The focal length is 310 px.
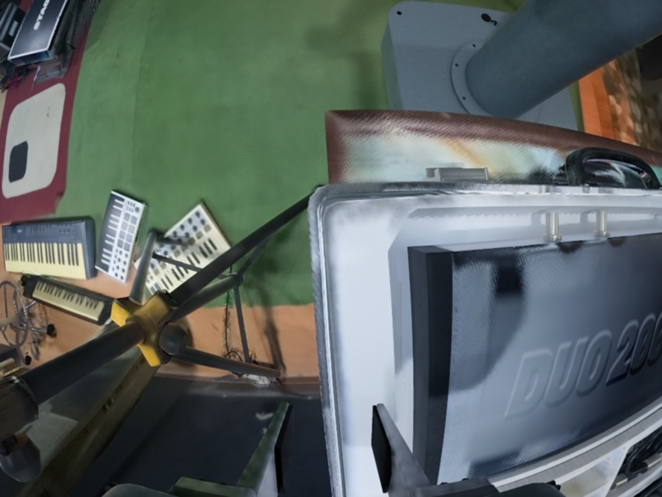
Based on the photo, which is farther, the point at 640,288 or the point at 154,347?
the point at 154,347

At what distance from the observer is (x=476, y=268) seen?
159 mm

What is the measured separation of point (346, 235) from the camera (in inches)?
6.19

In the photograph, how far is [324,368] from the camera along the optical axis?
158 millimetres

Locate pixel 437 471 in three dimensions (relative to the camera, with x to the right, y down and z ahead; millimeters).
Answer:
(75, 158, 174)

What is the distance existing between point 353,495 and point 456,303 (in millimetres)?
154

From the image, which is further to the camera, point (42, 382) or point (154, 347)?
point (154, 347)

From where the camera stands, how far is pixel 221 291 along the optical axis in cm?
76.4

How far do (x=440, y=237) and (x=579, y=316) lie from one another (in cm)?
11.6

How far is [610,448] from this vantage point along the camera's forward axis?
175 mm

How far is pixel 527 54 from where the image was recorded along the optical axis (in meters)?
0.378

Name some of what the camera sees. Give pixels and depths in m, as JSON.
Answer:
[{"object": "black tripod stand", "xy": [59, 375], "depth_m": 0.224}, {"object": "blue grey keyboard", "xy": [46, 242], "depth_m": 0.955}, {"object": "black slim keyboard", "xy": [52, 296], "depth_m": 0.938}, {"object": "white mini keyboard", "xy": [125, 236], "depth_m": 0.985}]

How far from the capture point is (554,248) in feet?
0.516

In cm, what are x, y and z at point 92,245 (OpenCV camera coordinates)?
(-95.9, -1.2, 100.2)

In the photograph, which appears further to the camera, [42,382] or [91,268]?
[91,268]

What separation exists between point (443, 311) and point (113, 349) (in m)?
0.398

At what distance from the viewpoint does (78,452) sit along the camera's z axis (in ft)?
1.273

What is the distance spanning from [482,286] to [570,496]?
0.973 ft
